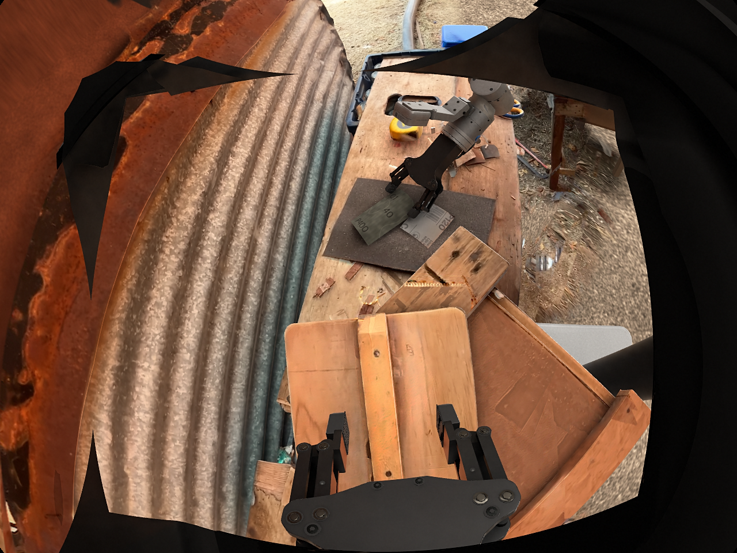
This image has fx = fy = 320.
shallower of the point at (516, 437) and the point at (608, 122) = point at (516, 437)
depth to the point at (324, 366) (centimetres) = 24
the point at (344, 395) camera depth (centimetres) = 23
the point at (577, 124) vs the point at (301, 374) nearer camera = point at (301, 374)
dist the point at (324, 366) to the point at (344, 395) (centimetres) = 3
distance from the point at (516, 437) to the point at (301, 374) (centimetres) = 18
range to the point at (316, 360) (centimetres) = 24
